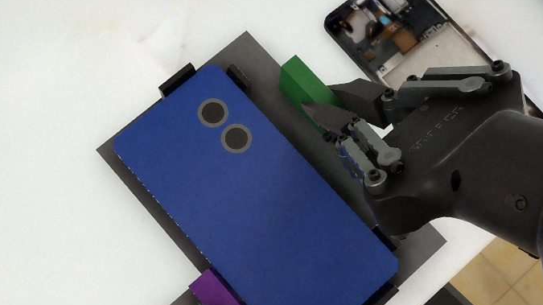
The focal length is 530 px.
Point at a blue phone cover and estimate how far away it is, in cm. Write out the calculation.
Location: (241, 158)
Opposite edges: (202, 253), (308, 162)
Span in the image = sqrt((308 - 202)**2 + (253 - 162)**2) = 140 px
True span ~ 8.4 cm
Distance = focal length * true span / span in the image = 530 * 8.4 / 140 = 31.8 cm
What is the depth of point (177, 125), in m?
0.328
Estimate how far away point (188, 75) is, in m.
0.336
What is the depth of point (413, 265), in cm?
32.8
